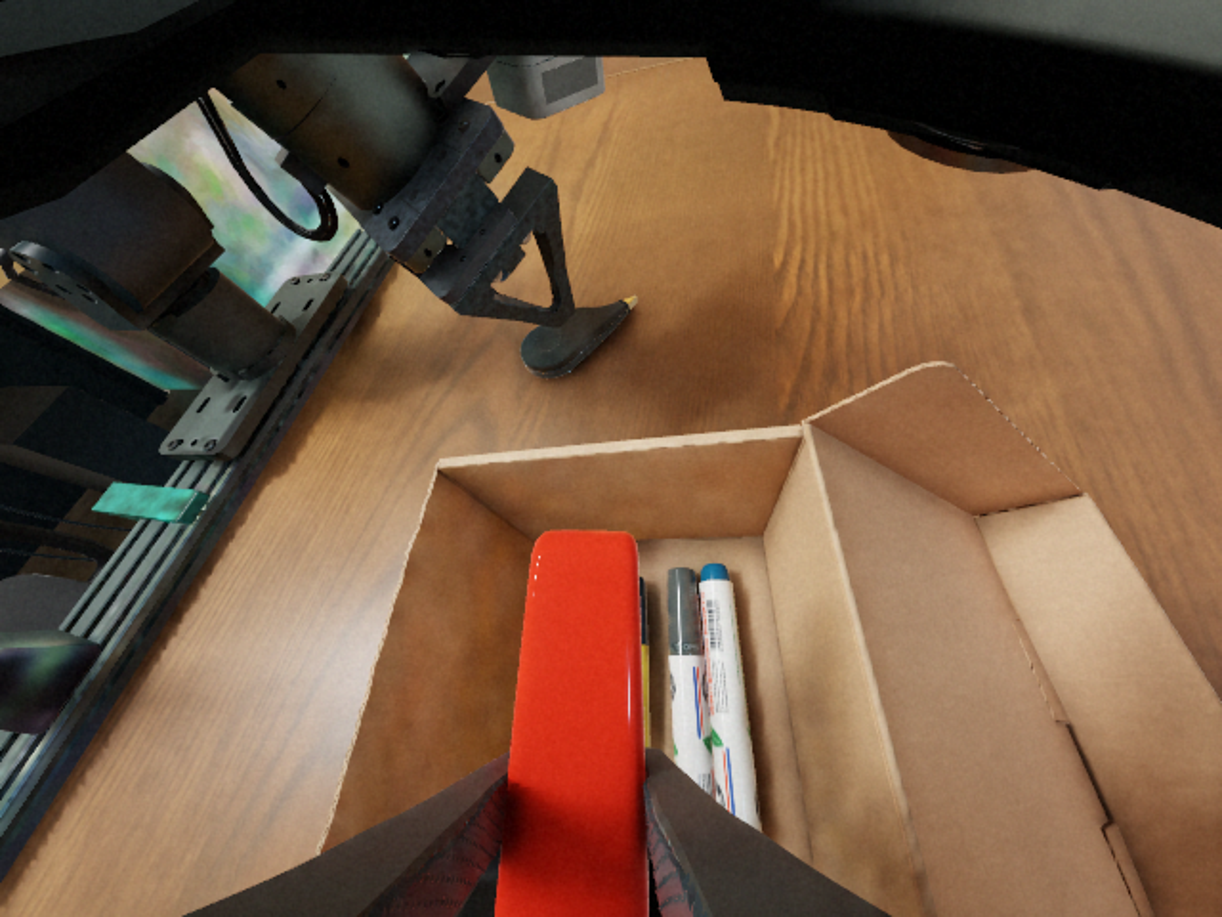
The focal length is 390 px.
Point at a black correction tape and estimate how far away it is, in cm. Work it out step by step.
Pixel: (577, 339)
Opposite edges: (525, 363), (629, 311)
Span in the image = sqrt((629 - 525)^2 + (363 - 311)^2) = 116 px
Physical span ≈ 9.1 cm
Distance = focal length * physical span / span in the image = 390 * 9.1 / 116 = 30.6 cm
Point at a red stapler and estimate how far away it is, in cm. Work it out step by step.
Pixel: (569, 738)
Opposite edges: (514, 724), (643, 724)
Span in the image = 643 - 514 = 129 px
Physical span ≈ 2.0 cm
Distance = focal length * physical span / span in the image = 390 * 2.0 / 129 = 6.0 cm
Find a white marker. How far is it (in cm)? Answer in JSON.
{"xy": [720, 677], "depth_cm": 16.6}
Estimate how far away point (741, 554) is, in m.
0.204
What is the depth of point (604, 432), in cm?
26.2
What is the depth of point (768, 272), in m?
0.303
